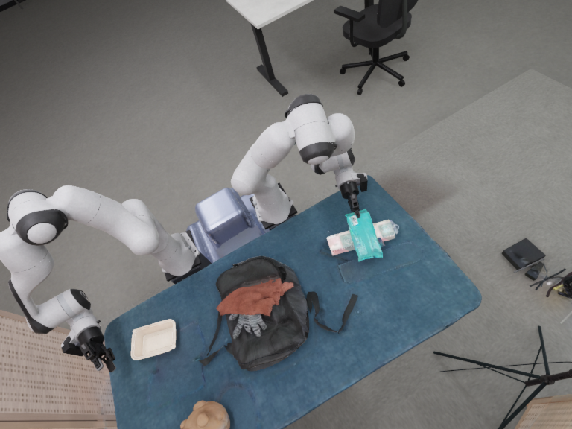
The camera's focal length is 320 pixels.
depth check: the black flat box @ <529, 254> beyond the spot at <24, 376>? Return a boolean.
true

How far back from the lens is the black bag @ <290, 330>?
1.18 m

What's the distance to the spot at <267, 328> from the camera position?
1.21 m

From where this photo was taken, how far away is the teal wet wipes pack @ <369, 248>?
1.26 m

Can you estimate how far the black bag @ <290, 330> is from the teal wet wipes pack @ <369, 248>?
0.43 m

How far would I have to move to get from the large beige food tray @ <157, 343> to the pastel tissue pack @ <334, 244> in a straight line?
0.83 m

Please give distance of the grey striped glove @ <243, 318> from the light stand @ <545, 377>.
1.26 m

